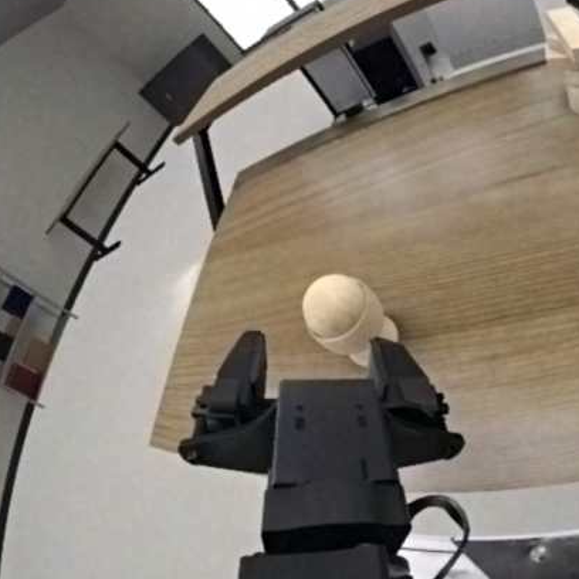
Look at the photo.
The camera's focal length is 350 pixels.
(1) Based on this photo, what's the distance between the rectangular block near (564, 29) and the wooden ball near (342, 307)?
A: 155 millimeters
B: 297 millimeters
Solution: B: 297 millimeters
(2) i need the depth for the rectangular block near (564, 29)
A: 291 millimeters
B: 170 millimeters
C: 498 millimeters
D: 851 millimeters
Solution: B: 170 millimeters
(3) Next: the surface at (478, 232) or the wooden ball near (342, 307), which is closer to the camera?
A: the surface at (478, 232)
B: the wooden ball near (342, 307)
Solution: B: the wooden ball near (342, 307)
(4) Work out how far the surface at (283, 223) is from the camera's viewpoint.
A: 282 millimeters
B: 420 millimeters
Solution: B: 420 millimeters
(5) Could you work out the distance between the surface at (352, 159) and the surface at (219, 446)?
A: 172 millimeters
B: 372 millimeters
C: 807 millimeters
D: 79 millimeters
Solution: B: 372 millimeters
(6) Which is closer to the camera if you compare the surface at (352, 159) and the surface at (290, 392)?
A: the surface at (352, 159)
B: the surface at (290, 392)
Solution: B: the surface at (290, 392)
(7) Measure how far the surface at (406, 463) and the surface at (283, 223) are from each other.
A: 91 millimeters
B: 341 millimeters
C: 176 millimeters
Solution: B: 341 millimeters
